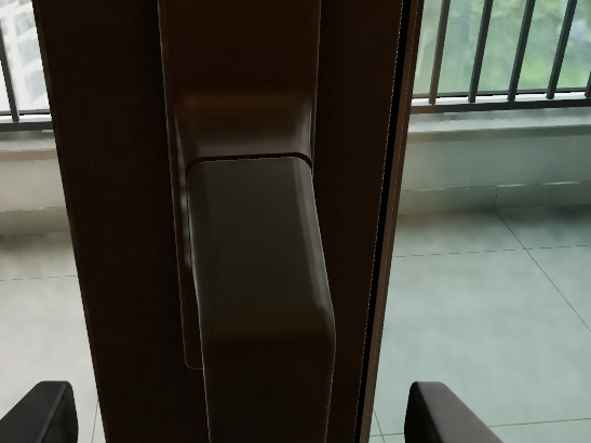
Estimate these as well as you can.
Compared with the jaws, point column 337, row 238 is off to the right.
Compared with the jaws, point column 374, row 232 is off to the right.
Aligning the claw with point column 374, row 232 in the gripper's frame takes 3.4 cm right and 2.0 cm down.
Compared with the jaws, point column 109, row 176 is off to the left.
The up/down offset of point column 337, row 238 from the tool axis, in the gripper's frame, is 2.1 cm down.
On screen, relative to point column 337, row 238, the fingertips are lower.
